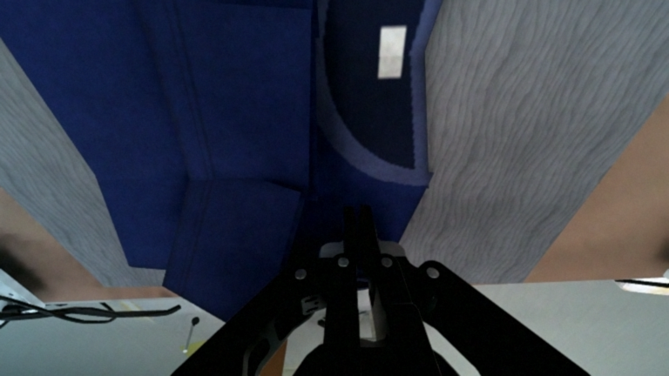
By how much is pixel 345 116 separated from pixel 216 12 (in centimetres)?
7.4

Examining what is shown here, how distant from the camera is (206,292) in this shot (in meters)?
0.138

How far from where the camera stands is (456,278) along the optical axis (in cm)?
9.4

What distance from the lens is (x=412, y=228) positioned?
0.192 m

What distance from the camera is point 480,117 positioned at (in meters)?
0.139

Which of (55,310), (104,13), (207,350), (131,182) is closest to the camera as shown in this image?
(207,350)

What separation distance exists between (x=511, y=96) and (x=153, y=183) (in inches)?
9.00

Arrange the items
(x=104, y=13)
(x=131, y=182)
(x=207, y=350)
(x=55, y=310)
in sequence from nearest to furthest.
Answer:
(x=207, y=350)
(x=104, y=13)
(x=131, y=182)
(x=55, y=310)

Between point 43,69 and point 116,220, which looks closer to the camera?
point 43,69

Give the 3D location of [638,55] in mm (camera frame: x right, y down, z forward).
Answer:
(158, -69, 120)

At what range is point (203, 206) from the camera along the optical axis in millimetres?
142

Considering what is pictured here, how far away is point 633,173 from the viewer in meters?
0.250

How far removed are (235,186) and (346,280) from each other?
8.4 cm

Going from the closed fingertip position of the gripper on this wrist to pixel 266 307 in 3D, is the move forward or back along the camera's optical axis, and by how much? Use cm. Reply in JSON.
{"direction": "back", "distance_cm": 6.0}

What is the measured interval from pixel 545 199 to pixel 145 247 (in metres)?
0.305

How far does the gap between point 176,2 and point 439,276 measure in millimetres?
158

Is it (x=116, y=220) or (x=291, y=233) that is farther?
(x=116, y=220)

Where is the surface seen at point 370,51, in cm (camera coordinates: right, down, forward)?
(1.8, -6.8, 11.5)

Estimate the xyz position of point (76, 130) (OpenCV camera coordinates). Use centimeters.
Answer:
(-15.1, -3.3, 13.5)

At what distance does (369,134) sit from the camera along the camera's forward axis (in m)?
0.140

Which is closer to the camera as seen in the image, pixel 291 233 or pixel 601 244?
pixel 291 233

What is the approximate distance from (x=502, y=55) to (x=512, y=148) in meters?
0.060

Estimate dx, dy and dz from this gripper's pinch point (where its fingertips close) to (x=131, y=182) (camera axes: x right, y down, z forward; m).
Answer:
(-0.151, -0.022, 0.009)

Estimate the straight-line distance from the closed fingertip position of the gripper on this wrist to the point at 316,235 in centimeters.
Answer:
5.4

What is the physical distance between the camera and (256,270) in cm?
12.8

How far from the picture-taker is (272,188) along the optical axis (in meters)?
0.129

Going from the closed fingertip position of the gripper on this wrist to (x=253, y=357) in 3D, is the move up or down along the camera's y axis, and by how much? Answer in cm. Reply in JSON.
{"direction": "down", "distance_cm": 4.7}
